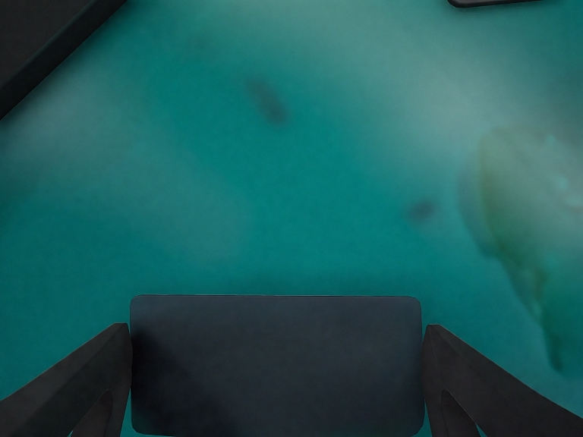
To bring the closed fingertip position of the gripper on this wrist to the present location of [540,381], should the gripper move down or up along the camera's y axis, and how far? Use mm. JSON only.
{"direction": "down", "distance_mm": 27}

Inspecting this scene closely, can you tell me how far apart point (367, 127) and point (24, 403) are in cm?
13.1

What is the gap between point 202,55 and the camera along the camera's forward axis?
161 mm

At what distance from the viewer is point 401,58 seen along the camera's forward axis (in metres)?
0.165

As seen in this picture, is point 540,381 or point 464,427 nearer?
point 464,427

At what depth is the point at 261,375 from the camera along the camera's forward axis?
0.108 m

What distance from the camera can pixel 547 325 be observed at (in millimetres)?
159

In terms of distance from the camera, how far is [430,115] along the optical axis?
0.164 m

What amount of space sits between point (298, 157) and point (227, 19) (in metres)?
0.057

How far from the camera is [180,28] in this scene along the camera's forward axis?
16.1 centimetres

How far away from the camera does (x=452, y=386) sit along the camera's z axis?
0.091m

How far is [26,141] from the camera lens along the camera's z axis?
0.155 m

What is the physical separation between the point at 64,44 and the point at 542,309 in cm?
19.1

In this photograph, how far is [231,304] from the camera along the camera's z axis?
110mm

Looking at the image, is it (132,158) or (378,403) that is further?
(132,158)

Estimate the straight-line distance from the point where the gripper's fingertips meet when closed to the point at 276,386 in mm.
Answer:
10

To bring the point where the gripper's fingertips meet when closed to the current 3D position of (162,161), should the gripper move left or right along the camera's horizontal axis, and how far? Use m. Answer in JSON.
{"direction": "left", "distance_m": 0.042}

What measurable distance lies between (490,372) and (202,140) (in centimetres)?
11.6

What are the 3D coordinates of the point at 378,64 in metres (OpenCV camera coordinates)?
(0.032, -0.057, 0.164)

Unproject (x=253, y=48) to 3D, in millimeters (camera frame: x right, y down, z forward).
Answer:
(-14, -62, 162)

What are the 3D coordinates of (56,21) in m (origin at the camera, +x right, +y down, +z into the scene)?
(-0.077, -0.065, 0.147)

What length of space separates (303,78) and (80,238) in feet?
0.316

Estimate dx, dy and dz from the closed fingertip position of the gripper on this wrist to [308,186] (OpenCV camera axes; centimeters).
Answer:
(0.9, -4.2, 5.1)

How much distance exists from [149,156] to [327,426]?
10.5 cm

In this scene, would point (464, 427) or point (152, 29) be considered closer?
point (464, 427)
